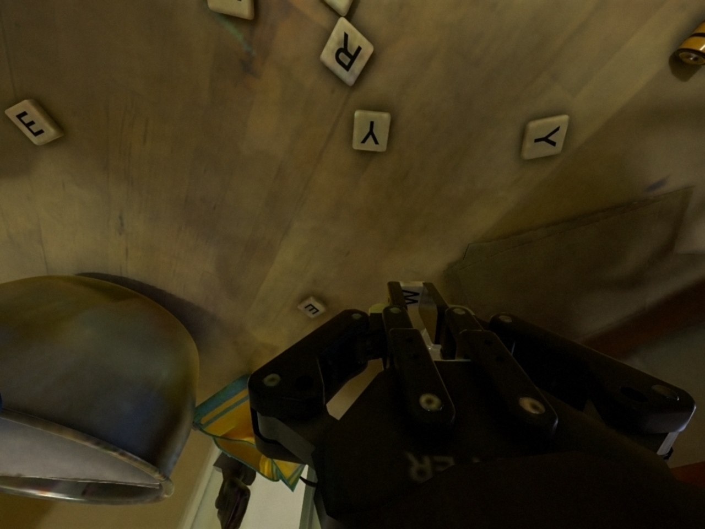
Operator: Depth difference? the spot at pixel (698, 169) vs. the spot at pixel (313, 47).
Robot: 2.4 cm.
Operator: At what distance from the camera does the spot at pixel (566, 43) appear?
Robot: 12.1 cm.
Operator: What distance is the spot at pixel (277, 108) from the camera at?
Robot: 14.3 cm.
Operator: I'd like to know which is nearer the camera: the spot at pixel (76, 54) or the spot at pixel (145, 307).
Robot: The spot at pixel (76, 54).
Operator: Estimate the camera's range to the spot at pixel (274, 400).
Robot: 7.5 cm.
Operator: The spot at pixel (313, 47) to the spot at pixel (566, 43), how far?
Robot: 11.7 cm.
